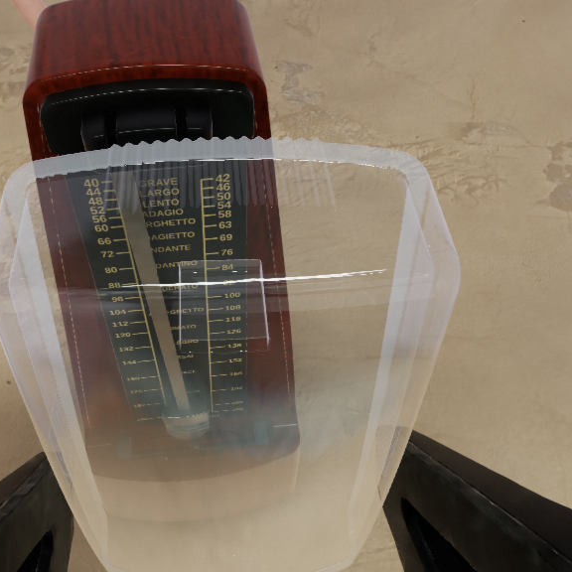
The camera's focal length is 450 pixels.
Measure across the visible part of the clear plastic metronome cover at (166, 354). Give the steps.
Actual size: about 3.7 cm
Edges: (5, 354), (437, 354)
Size in the image = 437 - 5 = 432 px
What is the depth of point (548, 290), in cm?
28.1
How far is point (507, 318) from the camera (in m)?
0.271
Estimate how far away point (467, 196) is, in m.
0.320
